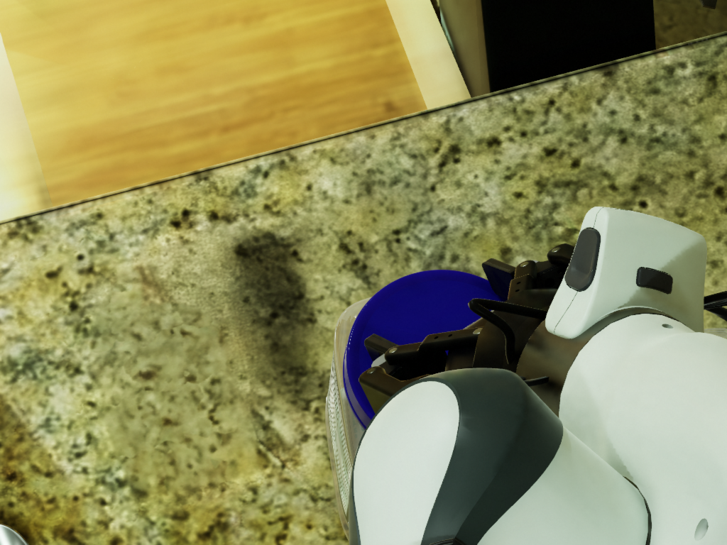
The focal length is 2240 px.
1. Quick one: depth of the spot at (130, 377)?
4.7 feet, roughly.
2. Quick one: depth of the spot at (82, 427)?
4.7 feet, roughly.
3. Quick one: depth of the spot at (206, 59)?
5.4 feet, roughly.
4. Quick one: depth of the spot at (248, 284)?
4.8 feet, roughly.
